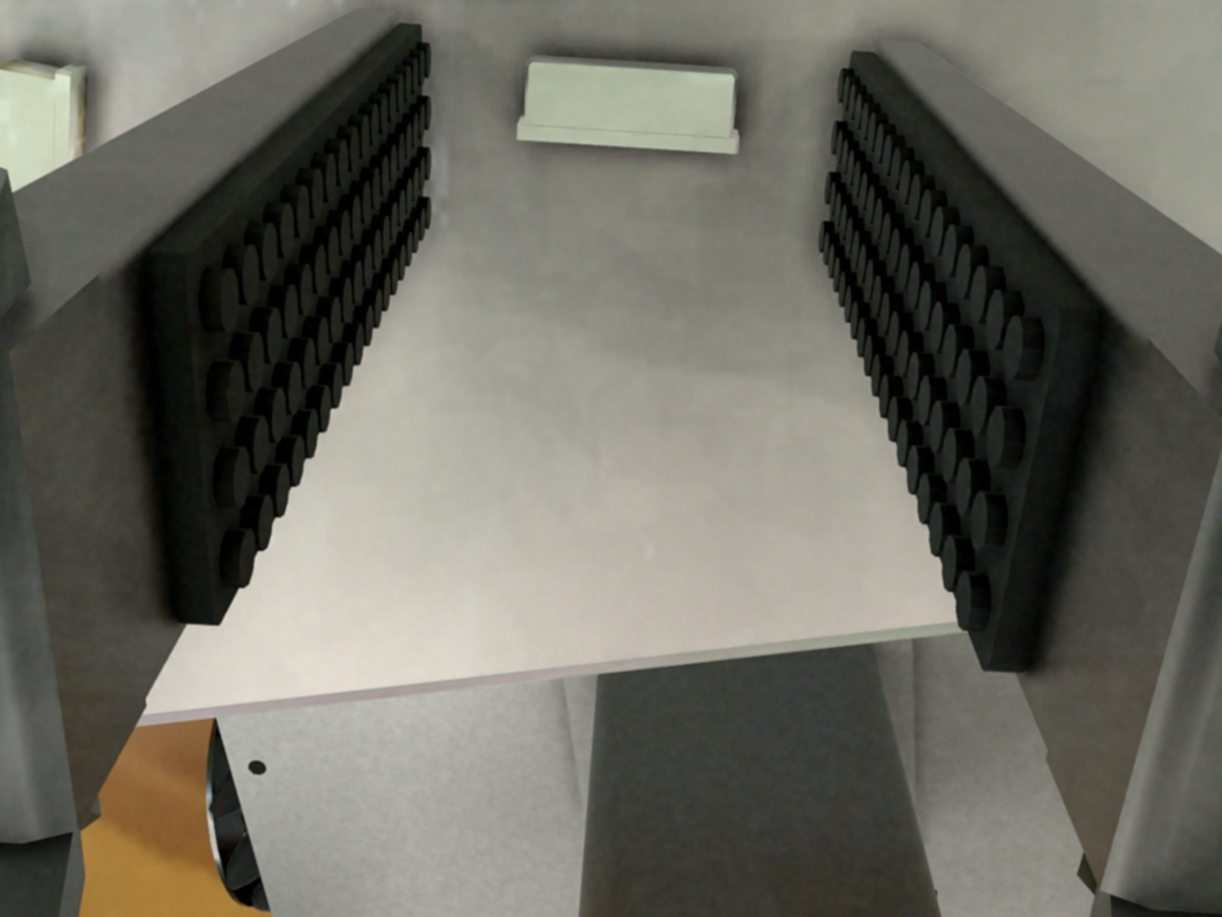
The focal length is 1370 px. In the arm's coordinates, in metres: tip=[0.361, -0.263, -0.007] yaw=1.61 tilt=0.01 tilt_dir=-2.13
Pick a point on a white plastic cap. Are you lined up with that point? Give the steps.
White plastic cap: pixel (610, 91)
Going straight down, the gripper lands at: (631, 126)
Gap right in the image ≈ -0.002 m
Gap up in the image ≈ 0.003 m
Image right, in the arm's axes = (cos(yaw), sin(yaw)) = (cos(1.61), sin(1.61)) = (-0.039, 0.999)
Image up, in the arm's axes = (-sin(yaw), cos(yaw)) = (-0.999, -0.039)
Move = gap right * image right + gap up * image up = -0.002 * (-0.039, 0.999) + 0.003 * (-0.999, -0.039) = (-0.003, -0.002) m
New position = tip + move = (0.361, -0.263) + (-0.003, -0.002) = (0.358, -0.265) m
Distance to move = sqrt((-0.003)^2 + (-0.002)^2) = 0.004 m
Lined up (within 0.02 m)? 0.004 < 0.02, so yes
